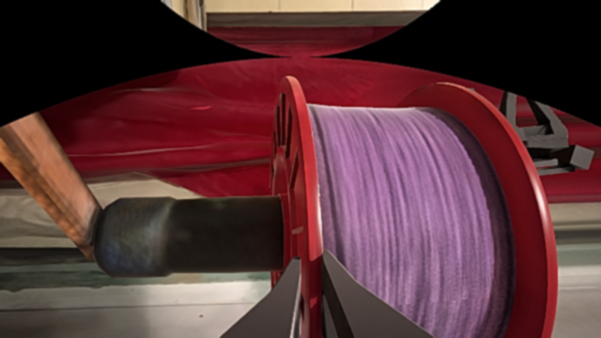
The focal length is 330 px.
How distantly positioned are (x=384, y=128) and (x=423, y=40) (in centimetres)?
15.7

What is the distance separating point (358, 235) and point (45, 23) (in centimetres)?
12.8

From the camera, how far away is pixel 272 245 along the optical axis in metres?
0.190

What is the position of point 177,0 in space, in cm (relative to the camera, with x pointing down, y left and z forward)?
(-27.5, 20.2, 54.2)

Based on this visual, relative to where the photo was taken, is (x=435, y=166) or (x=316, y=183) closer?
(x=316, y=183)

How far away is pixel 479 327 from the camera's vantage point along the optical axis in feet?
0.484

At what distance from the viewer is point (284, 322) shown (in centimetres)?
7.3

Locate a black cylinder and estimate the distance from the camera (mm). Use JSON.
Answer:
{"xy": [147, 242], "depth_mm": 179}

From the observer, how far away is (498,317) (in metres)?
0.147

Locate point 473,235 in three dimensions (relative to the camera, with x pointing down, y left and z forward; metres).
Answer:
(0.029, -0.075, 0.144)

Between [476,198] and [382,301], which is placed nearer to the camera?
[382,301]

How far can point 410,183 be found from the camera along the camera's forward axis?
147mm

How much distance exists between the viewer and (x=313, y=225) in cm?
11.7

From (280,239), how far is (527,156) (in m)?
0.127

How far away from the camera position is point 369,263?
134mm

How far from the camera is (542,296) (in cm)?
13.2

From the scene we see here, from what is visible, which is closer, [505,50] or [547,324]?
[505,50]

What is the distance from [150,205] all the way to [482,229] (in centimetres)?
17.1
